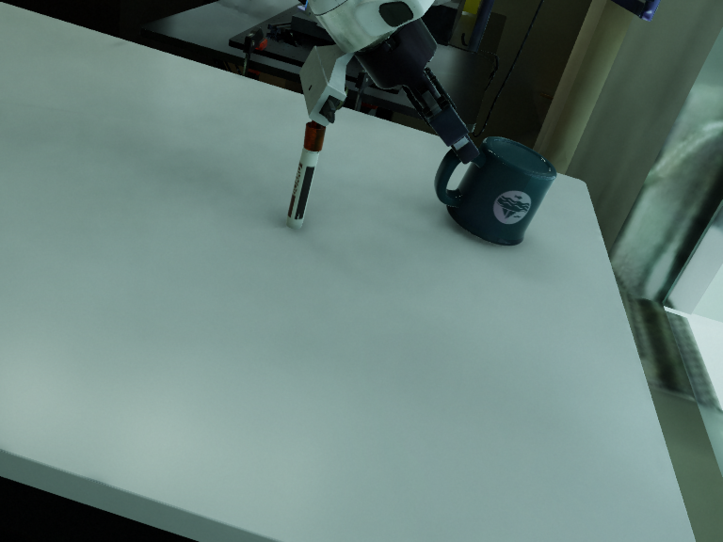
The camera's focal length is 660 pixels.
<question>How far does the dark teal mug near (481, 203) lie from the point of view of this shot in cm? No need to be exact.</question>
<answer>approx. 76 centimeters</answer>
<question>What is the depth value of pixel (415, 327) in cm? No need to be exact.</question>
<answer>approx. 61 centimeters</answer>
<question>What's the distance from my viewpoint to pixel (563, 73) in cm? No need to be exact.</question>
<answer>approx. 234 centimeters</answer>
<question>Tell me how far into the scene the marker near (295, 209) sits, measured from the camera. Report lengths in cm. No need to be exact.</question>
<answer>approx. 69 centimeters</answer>
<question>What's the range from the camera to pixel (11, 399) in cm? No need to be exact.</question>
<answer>approx. 44 centimeters</answer>
